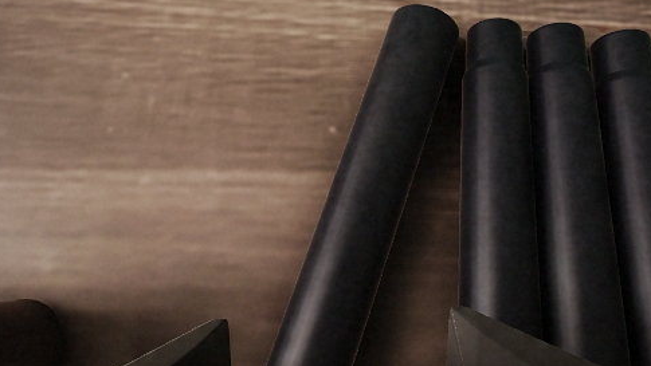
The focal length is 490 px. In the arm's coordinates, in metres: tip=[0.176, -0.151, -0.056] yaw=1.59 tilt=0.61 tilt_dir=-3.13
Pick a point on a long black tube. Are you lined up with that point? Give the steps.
Long black tube: at (326, 283)
Spot straight below the gripper: (336, 343)
Offset right in the image ≈ -0.003 m
Offset up in the image ≈ 0.015 m
Image right, in the arm's axes = (cos(yaw), sin(yaw)) = (cos(1.59), sin(1.59)) = (-0.019, 1.000)
Image up, in the arm's axes = (-sin(yaw), cos(yaw)) = (-1.000, -0.019)
Move = offset right × image right + offset up × image up = -0.003 × (-0.019, 1.000) + 0.015 × (-1.000, -0.019) = (-0.015, -0.003) m
Target = tip + move = (0.176, -0.151) + (-0.015, -0.003) = (0.161, -0.154) m
Distance to move = √((-0.015)² + (-0.003)²) = 0.015 m
Lined up (within 0.02 m)? 0.015 < 0.02, so yes
